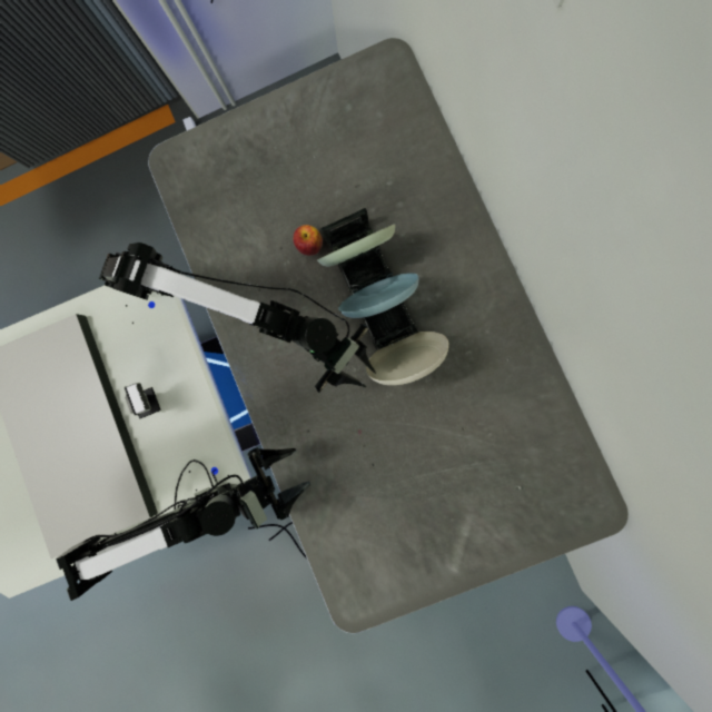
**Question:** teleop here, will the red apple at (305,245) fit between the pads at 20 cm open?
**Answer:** Yes.

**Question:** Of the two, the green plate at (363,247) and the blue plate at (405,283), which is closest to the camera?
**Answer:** The green plate.

